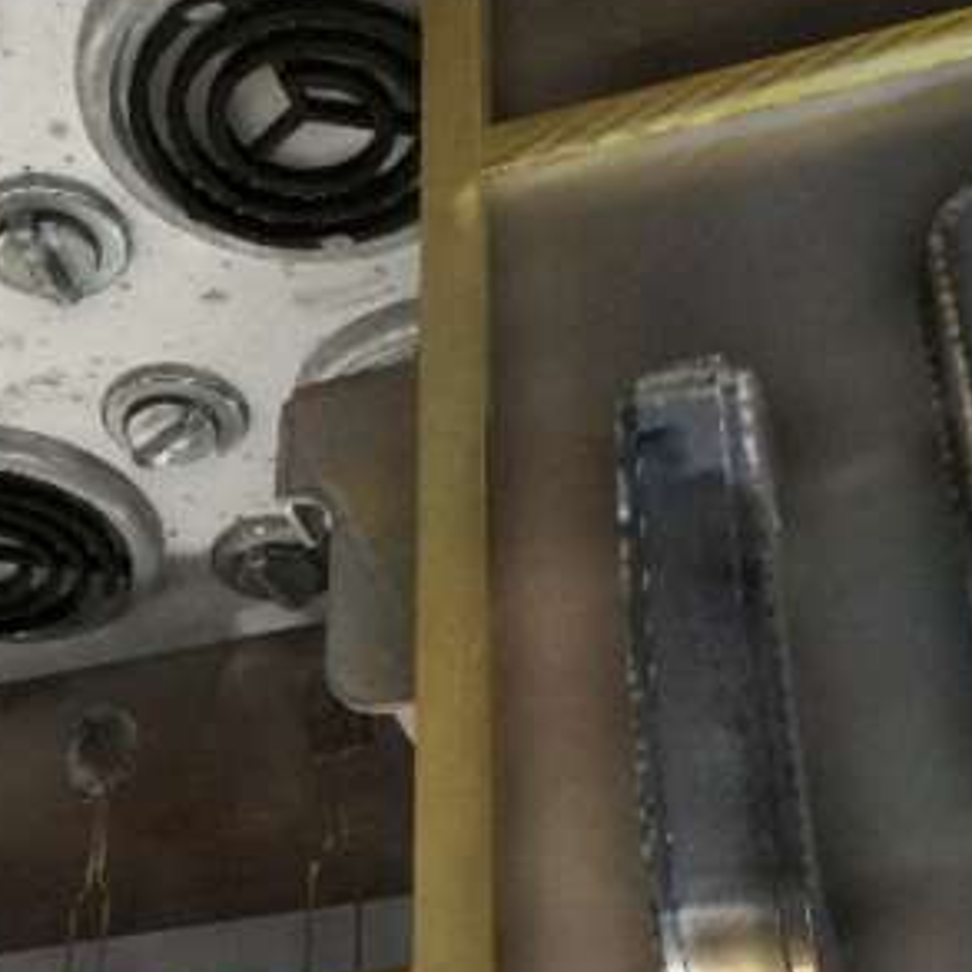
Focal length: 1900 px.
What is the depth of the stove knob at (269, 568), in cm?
78.2
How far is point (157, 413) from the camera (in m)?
0.68
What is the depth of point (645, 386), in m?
0.27
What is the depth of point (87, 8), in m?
0.54
